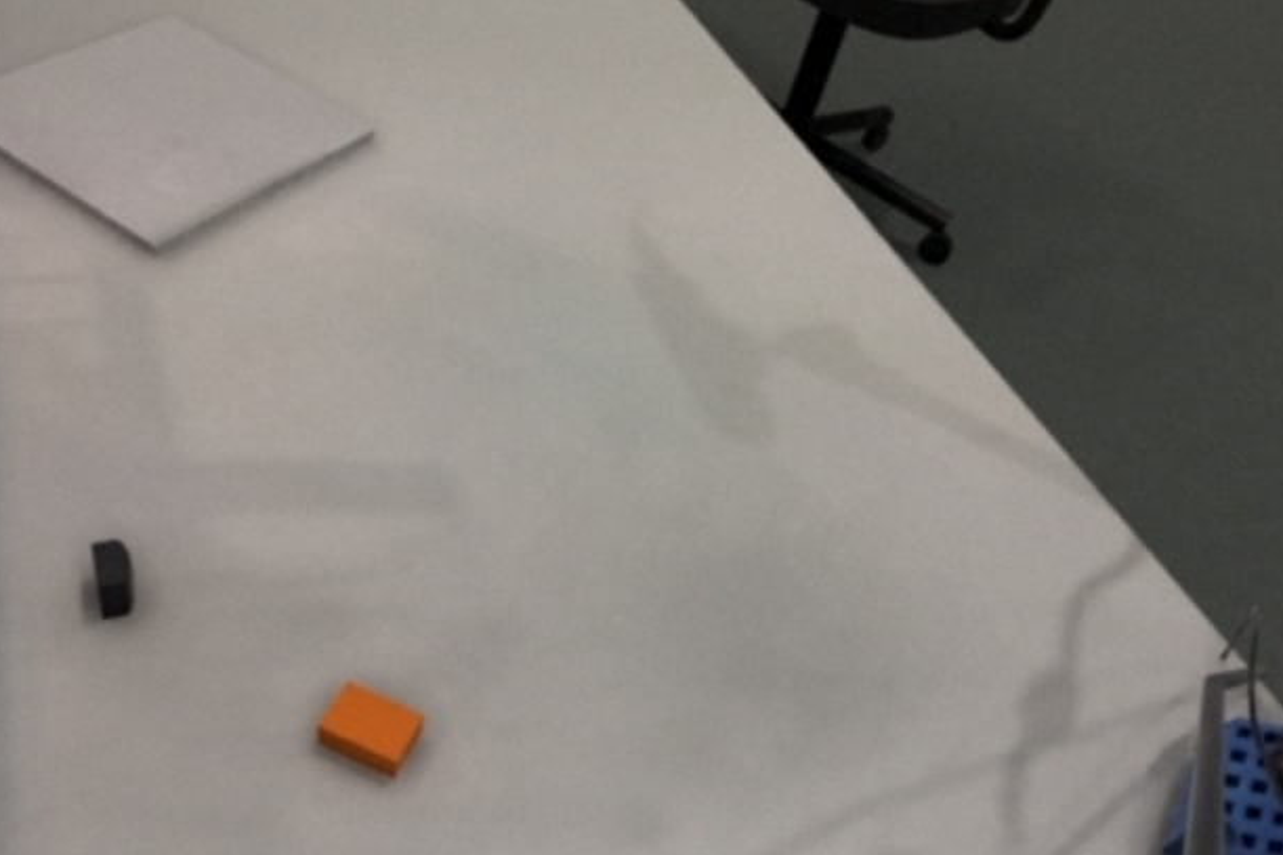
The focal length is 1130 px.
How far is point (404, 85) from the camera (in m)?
0.581
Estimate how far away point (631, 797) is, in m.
0.321
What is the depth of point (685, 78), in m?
0.652
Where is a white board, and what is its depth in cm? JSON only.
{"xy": [158, 143], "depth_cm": 49.0}
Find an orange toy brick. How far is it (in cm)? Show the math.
Position in the image: (381, 719)
Opposite edges: (328, 710), (411, 748)
Span in the image = sqrt((411 - 328)^2 + (748 - 710)^2) = 91 px
Real span ≈ 2.5 cm
Depth = focal length * real span / span in the image = 1130 * 2.5 / 91 = 31.0 cm
